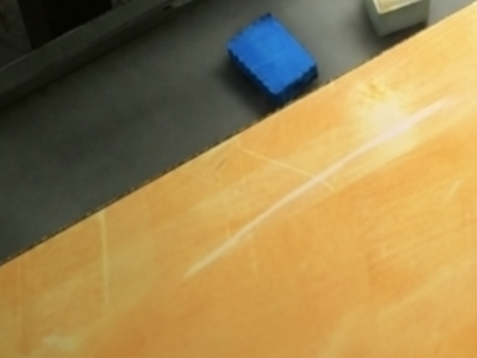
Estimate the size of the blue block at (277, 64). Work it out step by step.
Physical span ≈ 6.9 cm
Opposite edges: (244, 28), (302, 90)
Span in pixels = √((302 − 244)² + (90 − 28)²) = 85 px
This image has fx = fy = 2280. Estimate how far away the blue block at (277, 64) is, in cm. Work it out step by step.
Distance from the camera = focal length × physical span ÷ span in pixels = 2280 × 6.9 ÷ 85 = 185.1 cm
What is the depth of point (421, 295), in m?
1.580
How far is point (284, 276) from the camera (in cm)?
158.3
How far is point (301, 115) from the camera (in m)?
1.636
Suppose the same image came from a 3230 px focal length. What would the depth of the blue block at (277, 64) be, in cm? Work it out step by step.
Distance from the camera = focal length × physical span ÷ span in pixels = 3230 × 6.9 ÷ 85 = 262.2 cm
